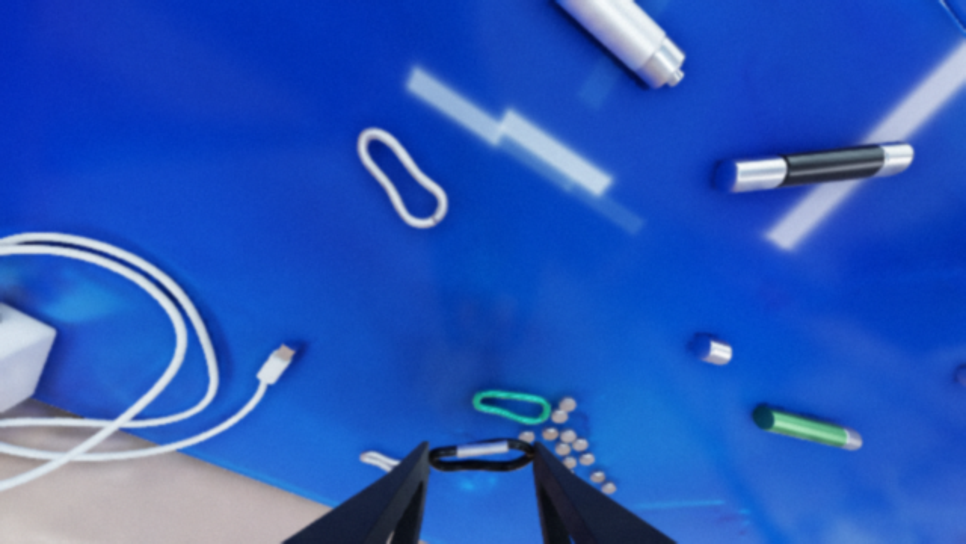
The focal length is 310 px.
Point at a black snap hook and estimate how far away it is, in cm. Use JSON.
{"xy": [455, 451], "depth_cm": 12.9}
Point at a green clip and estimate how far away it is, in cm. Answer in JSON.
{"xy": [548, 408], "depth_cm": 17.2}
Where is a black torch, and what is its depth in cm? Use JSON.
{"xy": [778, 171], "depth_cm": 11.2}
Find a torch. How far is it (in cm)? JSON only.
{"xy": [624, 34], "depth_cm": 9.7}
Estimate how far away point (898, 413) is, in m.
0.176
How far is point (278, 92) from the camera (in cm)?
11.5
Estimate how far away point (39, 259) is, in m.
0.144
